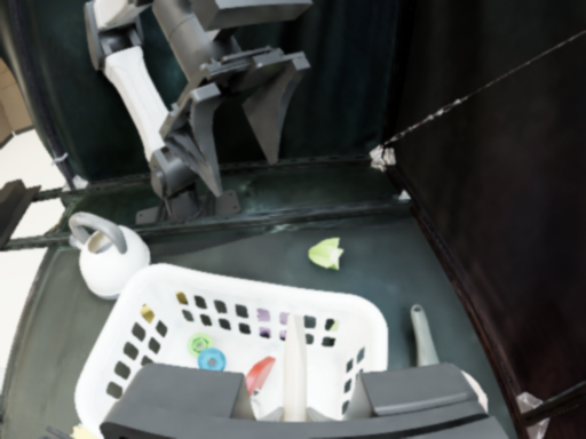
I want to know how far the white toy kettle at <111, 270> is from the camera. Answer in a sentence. The distance from the camera to the white toy kettle at <111, 270> is 36 centimetres.
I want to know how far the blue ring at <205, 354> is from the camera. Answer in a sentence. The distance from the camera to the blue ring at <205, 354> is 31 centimetres.
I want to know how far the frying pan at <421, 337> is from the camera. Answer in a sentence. The distance from the camera to the frying pan at <421, 337> is 32 centimetres.
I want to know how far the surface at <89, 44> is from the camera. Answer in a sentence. The distance from the camera to the surface at <89, 44> is 36 centimetres.
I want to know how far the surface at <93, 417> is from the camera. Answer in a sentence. The distance from the camera to the surface at <93, 417> is 18 centimetres.
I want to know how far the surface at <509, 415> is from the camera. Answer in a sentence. The distance from the camera to the surface at <509, 415> is 25 centimetres.
